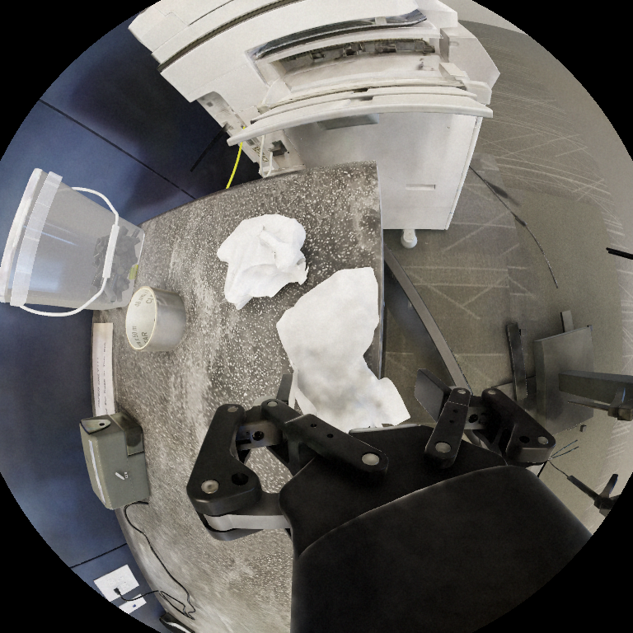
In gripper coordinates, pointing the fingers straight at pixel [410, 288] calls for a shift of 13.3 cm right and 5.1 cm up.
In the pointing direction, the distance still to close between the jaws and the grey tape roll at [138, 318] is 12.6 cm.
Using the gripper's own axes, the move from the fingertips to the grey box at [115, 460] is 34.1 cm left, 19.2 cm down and 4.7 cm forward.
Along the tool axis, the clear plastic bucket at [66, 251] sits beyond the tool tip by 6.9 cm.
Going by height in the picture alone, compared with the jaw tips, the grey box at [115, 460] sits lower.
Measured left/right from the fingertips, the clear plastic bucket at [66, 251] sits 37.8 cm left.
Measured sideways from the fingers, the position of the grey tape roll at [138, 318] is 27.8 cm left.
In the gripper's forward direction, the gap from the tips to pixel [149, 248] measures 20.9 cm.
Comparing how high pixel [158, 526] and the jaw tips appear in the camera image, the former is lower.
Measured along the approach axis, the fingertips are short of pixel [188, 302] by 13.5 cm.
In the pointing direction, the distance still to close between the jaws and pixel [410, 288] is 21.7 cm.
